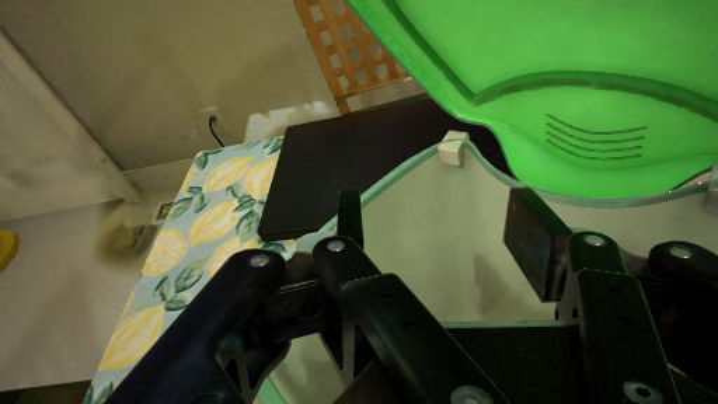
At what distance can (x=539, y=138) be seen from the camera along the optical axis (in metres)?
0.284

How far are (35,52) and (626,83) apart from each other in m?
1.951

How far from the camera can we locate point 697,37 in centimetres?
20.7

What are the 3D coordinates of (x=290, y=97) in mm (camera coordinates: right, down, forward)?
(-246, -378, 1735)

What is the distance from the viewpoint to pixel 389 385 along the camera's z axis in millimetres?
81

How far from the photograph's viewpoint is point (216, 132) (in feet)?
6.146

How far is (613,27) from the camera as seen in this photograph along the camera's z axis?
0.225m

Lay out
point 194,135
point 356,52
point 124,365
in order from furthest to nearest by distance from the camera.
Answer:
point 194,135 → point 356,52 → point 124,365

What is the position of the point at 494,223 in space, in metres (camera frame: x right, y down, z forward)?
(0.085, 0.014, 0.300)

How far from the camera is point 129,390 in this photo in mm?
77

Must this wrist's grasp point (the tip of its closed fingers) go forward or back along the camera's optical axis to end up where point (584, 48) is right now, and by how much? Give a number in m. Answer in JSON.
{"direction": "forward", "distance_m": 0.067}

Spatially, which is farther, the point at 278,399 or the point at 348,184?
the point at 348,184

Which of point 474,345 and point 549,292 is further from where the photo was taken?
point 549,292

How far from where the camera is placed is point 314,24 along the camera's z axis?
116.6cm

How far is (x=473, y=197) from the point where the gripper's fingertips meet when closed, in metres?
0.153

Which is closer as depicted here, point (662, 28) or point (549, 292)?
point (549, 292)

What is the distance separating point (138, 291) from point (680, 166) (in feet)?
2.006

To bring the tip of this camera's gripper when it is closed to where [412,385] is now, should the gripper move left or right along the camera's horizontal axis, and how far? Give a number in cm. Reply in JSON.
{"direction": "left", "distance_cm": 1.7}

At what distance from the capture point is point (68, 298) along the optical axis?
5.871 feet

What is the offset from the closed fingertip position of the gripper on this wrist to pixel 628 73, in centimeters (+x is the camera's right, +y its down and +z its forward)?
(10.4, -6.5, 6.1)

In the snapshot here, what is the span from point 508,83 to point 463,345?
21.2cm

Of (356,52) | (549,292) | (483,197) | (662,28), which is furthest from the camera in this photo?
(356,52)

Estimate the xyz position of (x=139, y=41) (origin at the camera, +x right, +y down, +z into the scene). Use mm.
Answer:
(-735, -538, 1605)

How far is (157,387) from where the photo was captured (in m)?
0.078

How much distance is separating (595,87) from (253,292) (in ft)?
0.696

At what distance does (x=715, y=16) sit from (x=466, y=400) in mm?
212

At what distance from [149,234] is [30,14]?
33.54 inches
